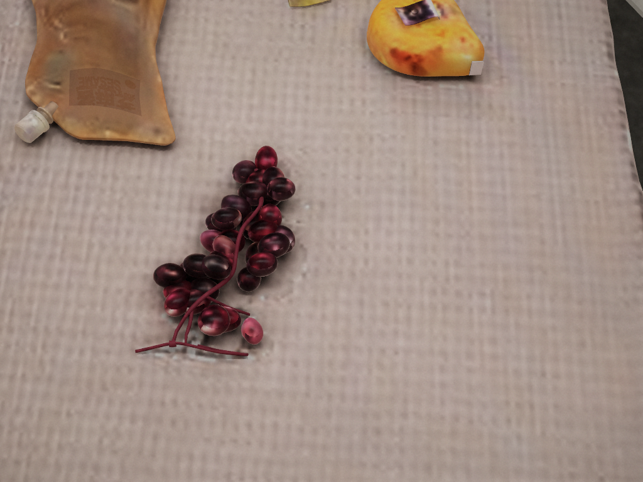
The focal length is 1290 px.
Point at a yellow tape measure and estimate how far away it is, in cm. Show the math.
Position in the image: (423, 42)
Endpoints: (366, 38), (478, 38)
Size in pixels = 478 - 366 = 112 px
Real size: about 8.5 cm
Distance = focal length * real size / size in pixels = 1290 * 8.5 / 112 = 97.9 cm
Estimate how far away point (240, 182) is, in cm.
92.4
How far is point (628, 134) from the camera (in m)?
0.99
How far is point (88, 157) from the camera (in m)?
0.94
